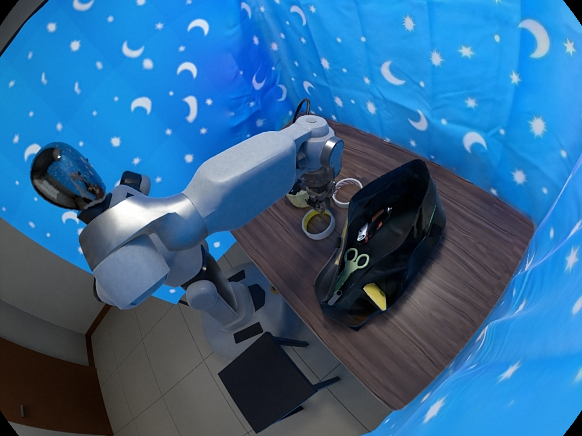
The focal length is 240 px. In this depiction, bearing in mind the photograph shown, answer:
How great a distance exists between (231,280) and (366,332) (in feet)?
3.272

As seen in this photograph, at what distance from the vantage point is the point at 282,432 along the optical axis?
0.969 metres

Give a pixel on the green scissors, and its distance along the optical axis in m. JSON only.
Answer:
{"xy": [348, 266], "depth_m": 0.592}

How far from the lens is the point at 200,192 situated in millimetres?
281

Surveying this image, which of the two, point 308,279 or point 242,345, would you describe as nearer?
point 308,279

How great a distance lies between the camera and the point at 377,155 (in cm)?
74.4

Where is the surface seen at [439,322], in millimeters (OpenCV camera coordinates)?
(331, 233, 432)

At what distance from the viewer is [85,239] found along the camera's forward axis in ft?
0.658

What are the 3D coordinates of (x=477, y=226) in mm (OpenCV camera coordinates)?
(481, 21, 490)

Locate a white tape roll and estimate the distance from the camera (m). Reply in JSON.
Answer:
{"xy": [310, 216], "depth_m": 0.723}

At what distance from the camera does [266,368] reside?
80.7 centimetres

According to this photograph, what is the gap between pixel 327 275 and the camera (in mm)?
527

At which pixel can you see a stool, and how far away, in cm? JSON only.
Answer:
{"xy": [271, 392], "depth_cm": 74.5}

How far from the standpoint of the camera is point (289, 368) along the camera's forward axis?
775mm

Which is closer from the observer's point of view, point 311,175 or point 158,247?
point 311,175

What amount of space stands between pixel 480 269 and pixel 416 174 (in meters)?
0.283

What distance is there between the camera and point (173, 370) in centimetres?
145.4

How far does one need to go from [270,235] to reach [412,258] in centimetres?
45.4

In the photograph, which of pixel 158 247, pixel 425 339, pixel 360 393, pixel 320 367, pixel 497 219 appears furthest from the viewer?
pixel 320 367

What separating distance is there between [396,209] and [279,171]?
16.40 inches
